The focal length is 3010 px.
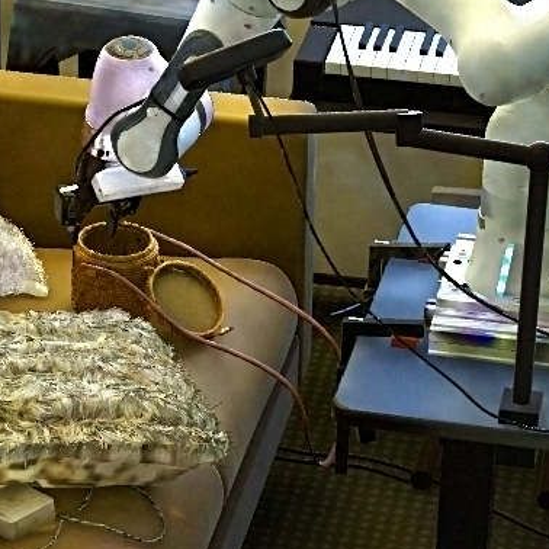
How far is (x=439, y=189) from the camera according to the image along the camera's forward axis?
551.8 cm

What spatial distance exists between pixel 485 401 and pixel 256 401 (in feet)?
2.464

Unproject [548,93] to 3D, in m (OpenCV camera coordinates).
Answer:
(0.353, -0.233, 3.892)

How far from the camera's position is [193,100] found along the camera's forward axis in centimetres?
414.5

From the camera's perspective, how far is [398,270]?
4132mm

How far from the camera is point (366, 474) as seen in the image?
199.95 inches

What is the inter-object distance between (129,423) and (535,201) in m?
0.710

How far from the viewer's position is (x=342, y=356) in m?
3.972

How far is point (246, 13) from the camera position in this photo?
4.091 meters

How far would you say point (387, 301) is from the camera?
13.290 feet

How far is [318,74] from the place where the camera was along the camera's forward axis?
498.0cm

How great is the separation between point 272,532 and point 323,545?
0.090 meters

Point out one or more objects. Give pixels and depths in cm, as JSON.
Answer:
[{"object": "round wicker bag", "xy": [112, 275], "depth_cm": 444.2}, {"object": "cream shaggy pillow", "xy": [102, 424], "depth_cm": 404.1}, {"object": "charger", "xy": [10, 501], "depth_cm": 402.4}]

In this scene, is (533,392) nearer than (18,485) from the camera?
Yes

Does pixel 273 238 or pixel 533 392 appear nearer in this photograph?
pixel 533 392

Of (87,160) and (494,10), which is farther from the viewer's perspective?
(87,160)

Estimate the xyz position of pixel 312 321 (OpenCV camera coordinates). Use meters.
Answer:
(0.059, 0.072, 4.584)

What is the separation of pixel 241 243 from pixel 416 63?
17.69 inches
